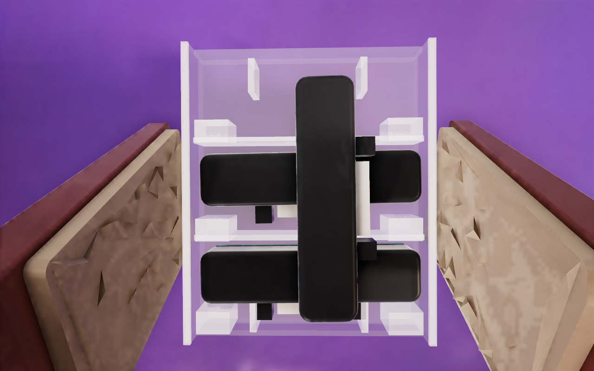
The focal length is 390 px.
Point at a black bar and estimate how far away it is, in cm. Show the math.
Position in the image: (327, 220)
Edges: (334, 75), (338, 322)
Apparent size = √((338 − 334)² + (322 − 75)²) = 247 px
Physical size ≈ 3.9 cm
Depth = focal length × physical size / apparent size = 390 × 3.9 / 247 = 6.2 cm
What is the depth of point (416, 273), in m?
0.068
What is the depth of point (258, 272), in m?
0.069
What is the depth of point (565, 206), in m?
0.039
